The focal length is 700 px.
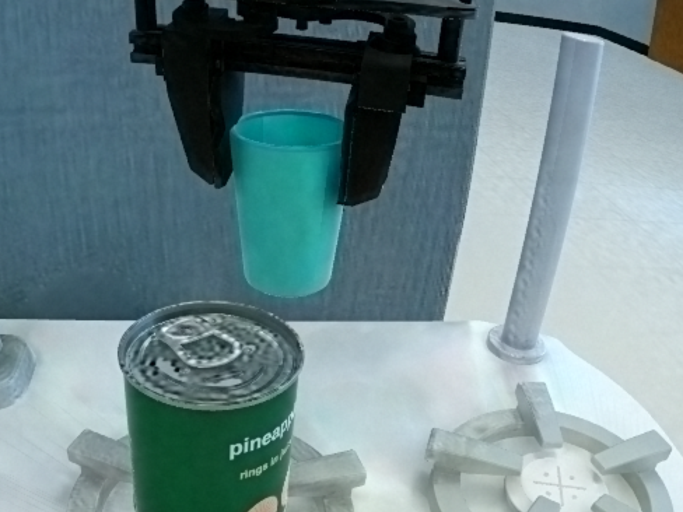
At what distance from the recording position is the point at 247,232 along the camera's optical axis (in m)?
0.223

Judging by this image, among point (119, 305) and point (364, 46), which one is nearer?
point (364, 46)

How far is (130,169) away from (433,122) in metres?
0.204

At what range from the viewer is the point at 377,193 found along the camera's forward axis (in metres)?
0.209

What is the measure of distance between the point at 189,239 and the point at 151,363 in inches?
9.66

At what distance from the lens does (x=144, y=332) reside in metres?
0.261

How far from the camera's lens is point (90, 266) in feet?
1.567

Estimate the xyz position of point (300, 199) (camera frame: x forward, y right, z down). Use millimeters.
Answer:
(210, -12, -17)

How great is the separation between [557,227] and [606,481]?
0.149 meters

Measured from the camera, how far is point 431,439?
33.1 centimetres

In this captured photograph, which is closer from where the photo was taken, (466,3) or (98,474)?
(466,3)

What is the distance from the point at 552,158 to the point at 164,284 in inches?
11.09

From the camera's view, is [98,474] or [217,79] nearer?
[217,79]

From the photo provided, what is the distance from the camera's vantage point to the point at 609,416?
40.0cm

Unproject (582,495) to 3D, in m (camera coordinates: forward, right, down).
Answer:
(0.320, 0.122, 0.116)

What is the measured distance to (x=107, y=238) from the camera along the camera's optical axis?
1.537ft

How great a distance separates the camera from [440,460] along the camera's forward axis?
0.327 m

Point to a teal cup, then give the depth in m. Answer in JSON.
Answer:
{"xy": [296, 186], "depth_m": 0.208}
